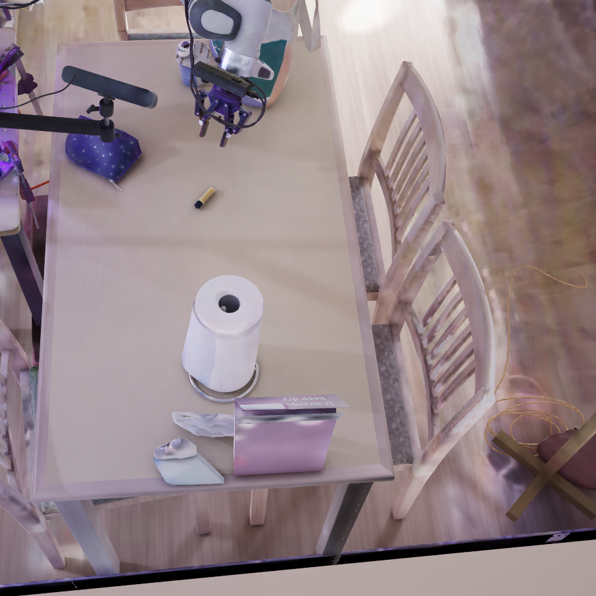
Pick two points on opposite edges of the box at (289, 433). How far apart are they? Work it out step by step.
True size ≈ 18.8 cm
Opposite edges: (233, 436), (332, 432)
Apparent size = √((332 - 233)² + (436 - 432)²) = 99 px
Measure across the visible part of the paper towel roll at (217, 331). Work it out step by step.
True size ≈ 14.2 cm
Opposite edges: (188, 327), (259, 339)
Apparent size = √((259 - 188)² + (339 - 327)²) = 72 px
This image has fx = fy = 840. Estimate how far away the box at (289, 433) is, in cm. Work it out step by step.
Distance = focal length × true size / apparent size = 840 × 18.8 / 99 = 159.5 cm
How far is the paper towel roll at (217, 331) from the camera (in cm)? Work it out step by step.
Distance = focal length × true size / apparent size = 840 × 14.2 / 72 = 165.7 cm
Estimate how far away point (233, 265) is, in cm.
201.6
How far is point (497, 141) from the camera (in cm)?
324.7
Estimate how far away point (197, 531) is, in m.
2.45
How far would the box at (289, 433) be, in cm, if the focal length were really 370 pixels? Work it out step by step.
Distance = focal length × true size / apparent size = 370 × 18.8 / 99 = 70.3 cm
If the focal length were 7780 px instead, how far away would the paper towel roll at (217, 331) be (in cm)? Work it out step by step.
Distance = focal length × true size / apparent size = 7780 × 14.2 / 72 = 1534.4 cm
